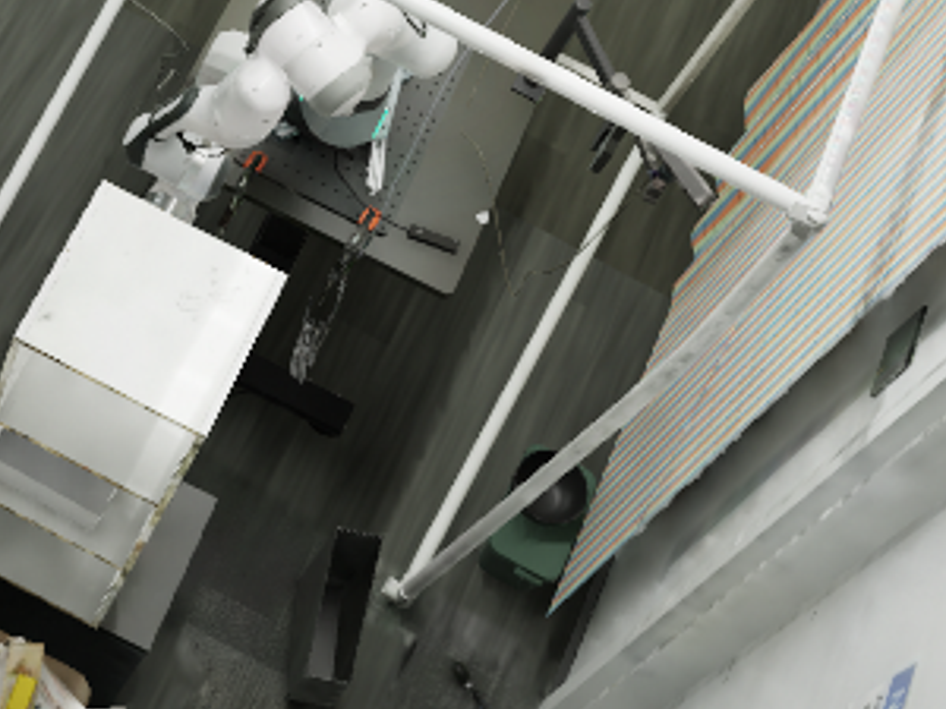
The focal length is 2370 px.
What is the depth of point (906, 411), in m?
3.377
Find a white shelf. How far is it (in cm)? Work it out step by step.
Position in the image: (105, 335)
Edges: (7, 352), (194, 453)
Apparent span = √((194 - 7)² + (453 - 352)²) = 213 px
Real span ≈ 31.0 cm
Depth = focal length · real span / apparent span = 2370 · 31.0 / 213 = 344.9 cm
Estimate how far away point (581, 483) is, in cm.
482.4
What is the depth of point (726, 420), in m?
4.074
